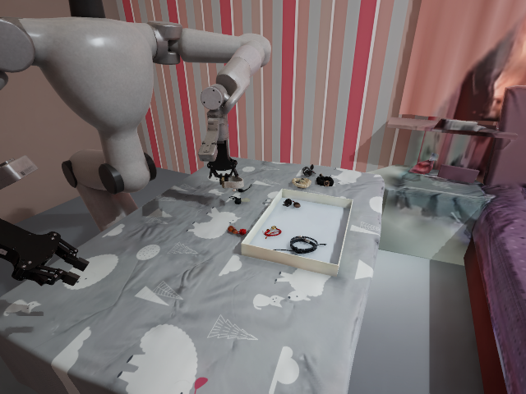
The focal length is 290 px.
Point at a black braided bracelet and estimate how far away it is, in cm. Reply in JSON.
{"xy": [309, 250], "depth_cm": 72.6}
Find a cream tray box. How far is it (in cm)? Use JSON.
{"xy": [331, 226], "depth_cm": 83.2}
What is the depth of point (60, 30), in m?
0.673
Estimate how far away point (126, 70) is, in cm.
77.0
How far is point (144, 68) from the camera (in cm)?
81.5
